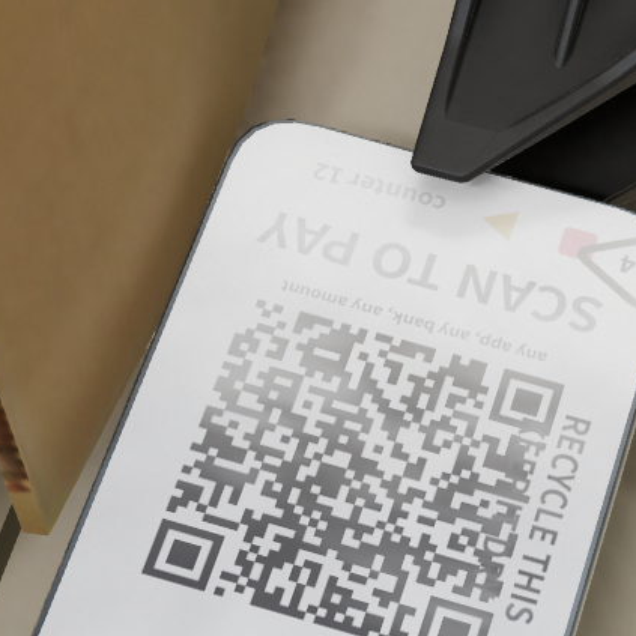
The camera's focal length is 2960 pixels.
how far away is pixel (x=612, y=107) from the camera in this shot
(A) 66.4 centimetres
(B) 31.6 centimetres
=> (A)
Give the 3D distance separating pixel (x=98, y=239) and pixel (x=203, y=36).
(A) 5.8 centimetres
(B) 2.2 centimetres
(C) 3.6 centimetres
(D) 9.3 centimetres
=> (A)
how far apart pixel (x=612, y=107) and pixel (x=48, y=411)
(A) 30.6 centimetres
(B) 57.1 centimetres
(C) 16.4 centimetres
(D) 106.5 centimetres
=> (C)
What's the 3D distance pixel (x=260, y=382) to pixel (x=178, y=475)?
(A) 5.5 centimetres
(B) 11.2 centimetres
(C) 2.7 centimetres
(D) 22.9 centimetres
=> (C)
